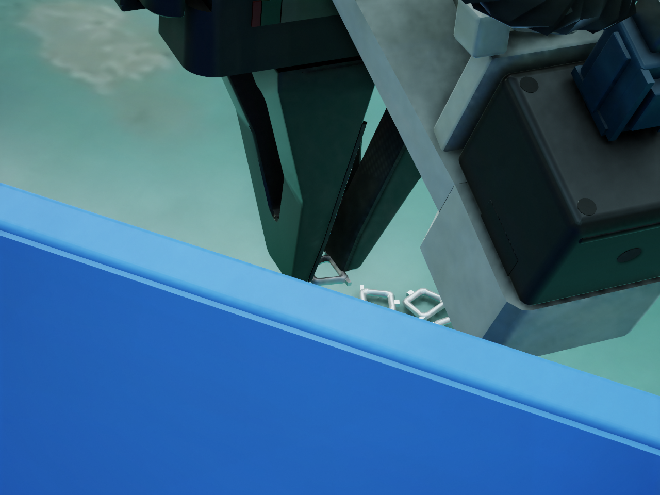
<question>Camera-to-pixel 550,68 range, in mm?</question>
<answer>approx. 274 millimeters</answer>
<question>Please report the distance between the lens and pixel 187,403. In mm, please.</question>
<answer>approx. 252 millimeters</answer>
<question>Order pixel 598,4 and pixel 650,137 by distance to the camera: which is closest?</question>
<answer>pixel 598,4</answer>
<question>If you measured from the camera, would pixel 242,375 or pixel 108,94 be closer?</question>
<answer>pixel 242,375</answer>
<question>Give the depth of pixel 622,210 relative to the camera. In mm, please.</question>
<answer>approx. 264 millimeters</answer>
